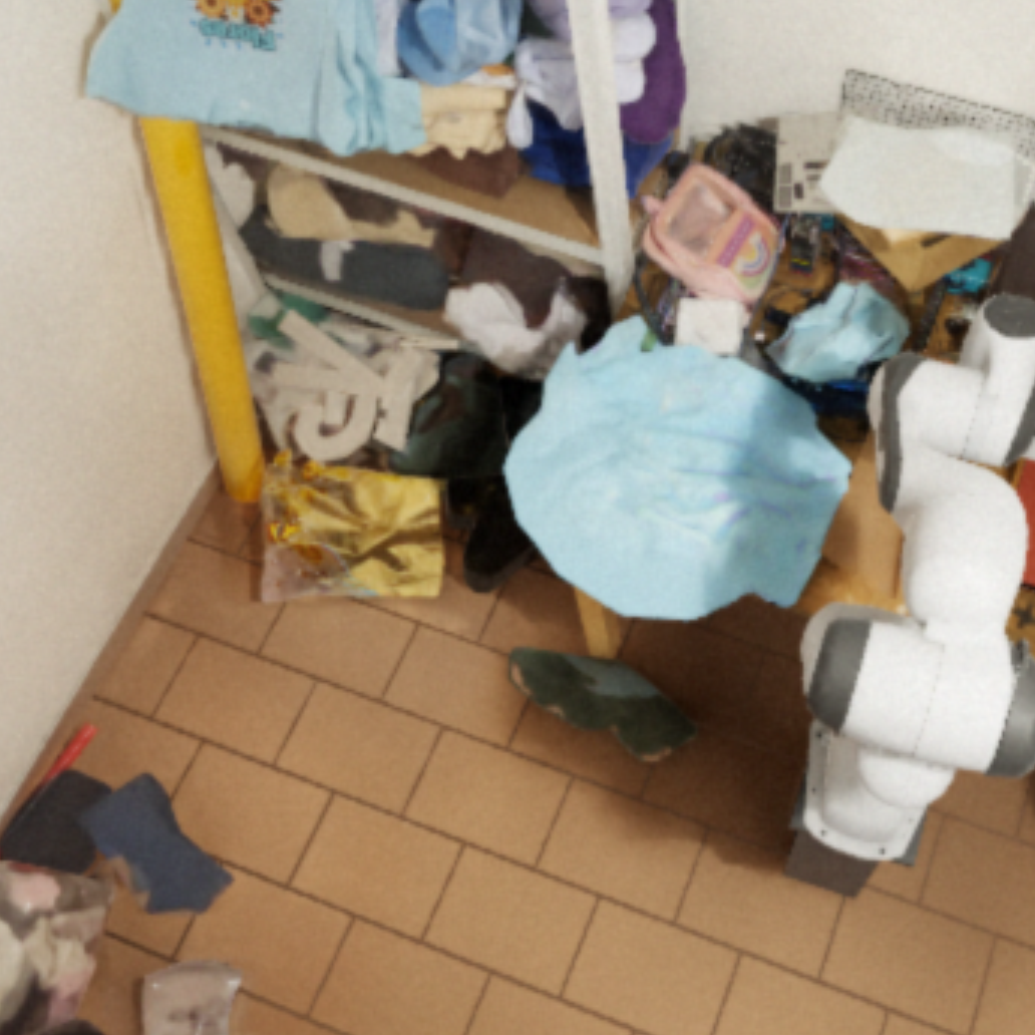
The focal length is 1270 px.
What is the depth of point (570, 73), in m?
1.872
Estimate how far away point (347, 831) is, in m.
2.450
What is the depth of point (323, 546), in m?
2.531
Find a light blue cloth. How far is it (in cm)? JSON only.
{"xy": [750, 488], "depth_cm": 186.2}
